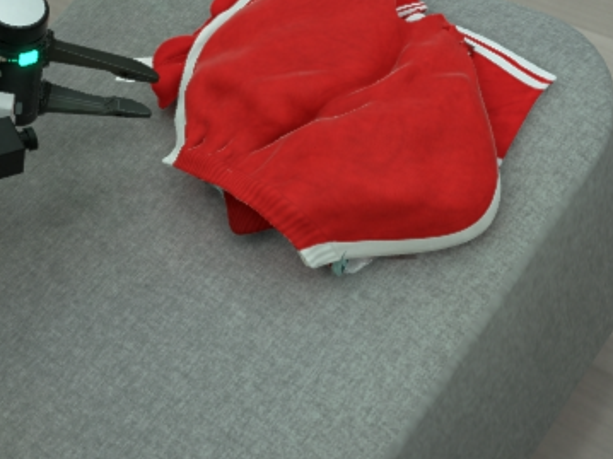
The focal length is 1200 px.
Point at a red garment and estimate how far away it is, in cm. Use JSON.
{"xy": [374, 162], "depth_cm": 81.9}
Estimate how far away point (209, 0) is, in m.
1.059
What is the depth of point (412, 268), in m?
0.852
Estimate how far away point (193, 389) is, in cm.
82.9
